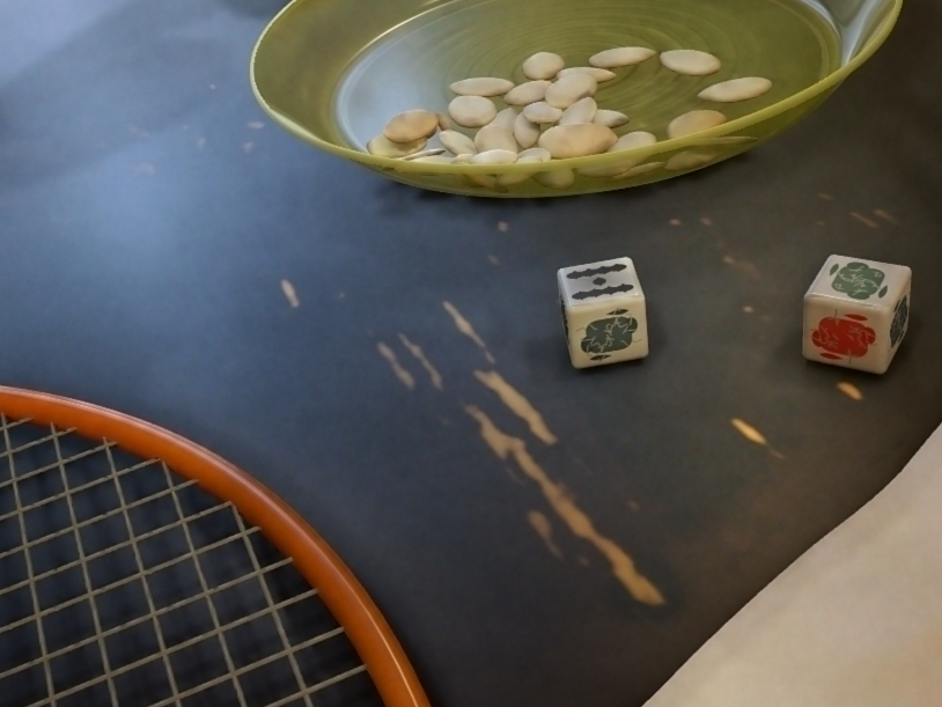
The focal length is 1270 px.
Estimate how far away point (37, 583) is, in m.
0.24
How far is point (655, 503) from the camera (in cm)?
22.9
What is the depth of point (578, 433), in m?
0.25
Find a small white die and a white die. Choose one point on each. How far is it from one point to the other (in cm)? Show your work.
Small white die: at (868, 296), depth ≈ 23.9 cm
White die: at (609, 317), depth ≈ 25.4 cm
Gap in the image plane ≈ 4.6 cm
Depth gap = 25.4 − 23.9 = 1.5 cm
Total distance = √(gap in the image plane² + depth gap²) = √(4.6² + 1.5²) = 4.8 cm
